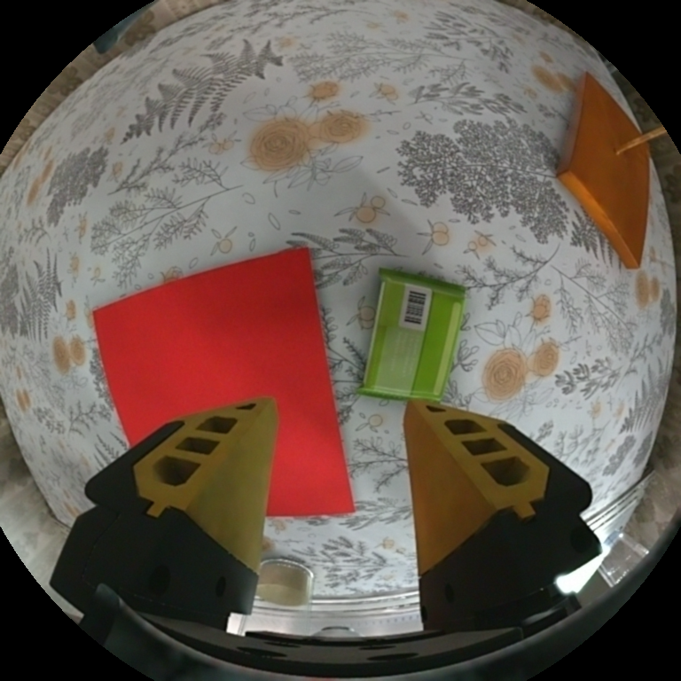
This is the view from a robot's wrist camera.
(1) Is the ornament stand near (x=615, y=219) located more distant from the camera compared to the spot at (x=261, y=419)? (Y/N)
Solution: Y
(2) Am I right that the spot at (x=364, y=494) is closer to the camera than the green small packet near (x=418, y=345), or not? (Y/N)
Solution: N
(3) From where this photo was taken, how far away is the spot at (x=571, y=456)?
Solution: 17.6 cm
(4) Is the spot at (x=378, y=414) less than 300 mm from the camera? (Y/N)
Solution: Y
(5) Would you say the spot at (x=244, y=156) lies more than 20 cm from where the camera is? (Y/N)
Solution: N
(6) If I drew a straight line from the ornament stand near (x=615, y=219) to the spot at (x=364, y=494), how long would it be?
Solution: 31.1 cm
